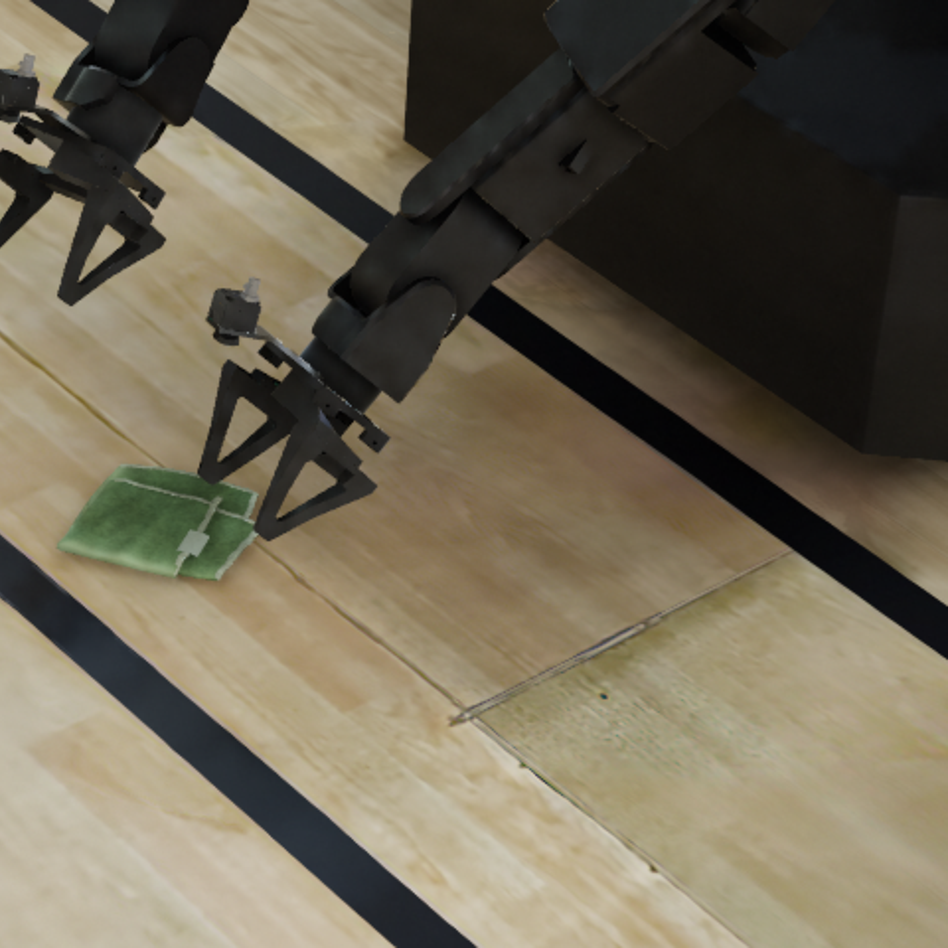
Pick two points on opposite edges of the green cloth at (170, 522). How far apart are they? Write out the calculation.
Real size: about 11.9 cm
Edge pixels: (87, 502), (252, 542)
Size in the image = sqrt((252 - 87)^2 + (542 - 502)^2) = 170 px
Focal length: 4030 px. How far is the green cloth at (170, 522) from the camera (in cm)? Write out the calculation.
Depth = focal length * real size / size in the image = 4030 * 11.9 / 170 = 282.1 cm
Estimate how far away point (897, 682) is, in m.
2.602
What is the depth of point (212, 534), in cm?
270.2
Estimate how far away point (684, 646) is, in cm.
262.6
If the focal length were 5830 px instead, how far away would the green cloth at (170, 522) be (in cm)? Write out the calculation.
Depth = focal length * real size / size in the image = 5830 * 11.9 / 170 = 408.1 cm
